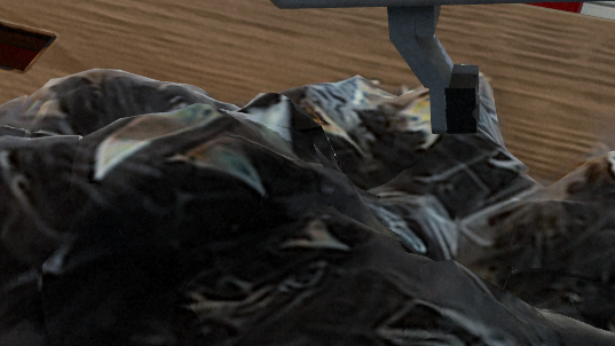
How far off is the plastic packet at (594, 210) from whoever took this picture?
Around 321 millimetres.

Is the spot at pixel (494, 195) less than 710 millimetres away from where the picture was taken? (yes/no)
yes

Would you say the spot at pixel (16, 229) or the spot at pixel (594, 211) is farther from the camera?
I think the spot at pixel (594, 211).

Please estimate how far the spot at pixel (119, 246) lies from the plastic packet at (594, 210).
Close to 163 millimetres.

